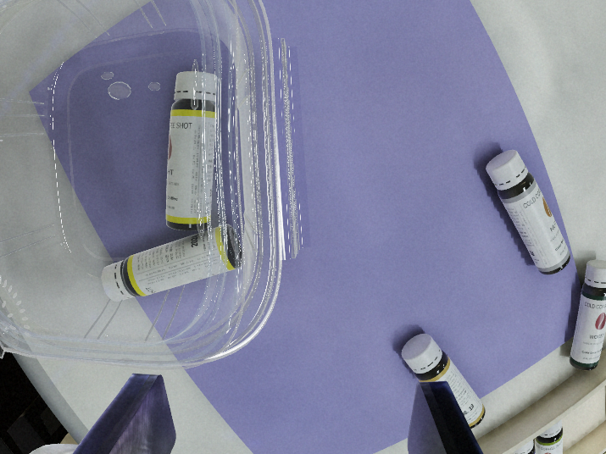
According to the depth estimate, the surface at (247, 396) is 24 cm from the camera.
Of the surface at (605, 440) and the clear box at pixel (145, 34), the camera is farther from the surface at (605, 440).
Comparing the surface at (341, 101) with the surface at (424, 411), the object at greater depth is the surface at (341, 101).
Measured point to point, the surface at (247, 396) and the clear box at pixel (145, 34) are 21 cm apart.
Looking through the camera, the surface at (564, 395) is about 24 cm away.
